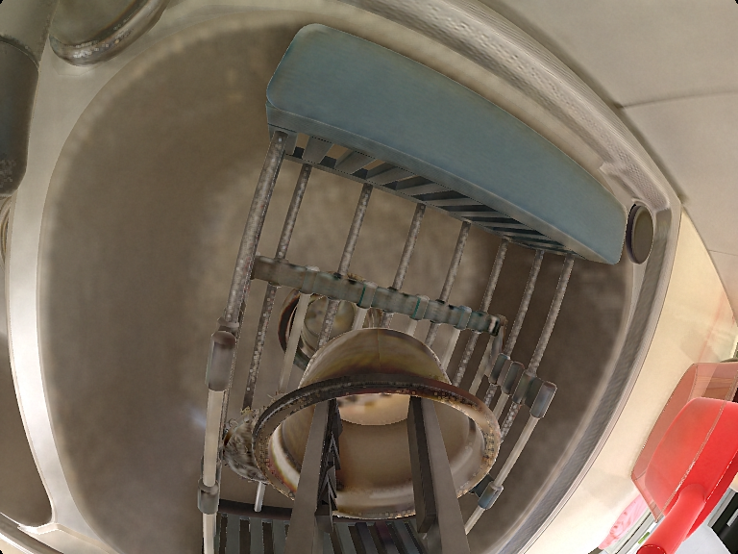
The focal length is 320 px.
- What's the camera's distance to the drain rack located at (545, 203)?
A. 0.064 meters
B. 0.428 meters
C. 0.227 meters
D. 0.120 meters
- D.
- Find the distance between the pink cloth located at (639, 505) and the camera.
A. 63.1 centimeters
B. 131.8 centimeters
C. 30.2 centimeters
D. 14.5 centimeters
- C.
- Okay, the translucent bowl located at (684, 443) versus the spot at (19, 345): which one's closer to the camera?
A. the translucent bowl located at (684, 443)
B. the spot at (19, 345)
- B.
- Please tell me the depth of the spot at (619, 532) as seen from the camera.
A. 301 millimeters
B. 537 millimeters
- A.
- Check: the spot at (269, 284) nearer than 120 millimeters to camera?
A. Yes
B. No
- B.
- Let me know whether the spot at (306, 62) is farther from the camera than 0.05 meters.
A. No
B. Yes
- B.
